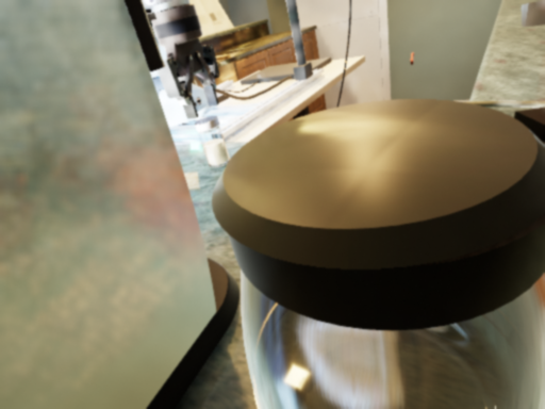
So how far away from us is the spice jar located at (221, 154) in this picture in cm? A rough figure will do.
Somewhere near 64 cm.
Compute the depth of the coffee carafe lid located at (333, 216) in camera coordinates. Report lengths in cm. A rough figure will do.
It's 9 cm away.
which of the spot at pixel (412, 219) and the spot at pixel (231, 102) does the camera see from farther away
The spot at pixel (231, 102) is the more distant one.
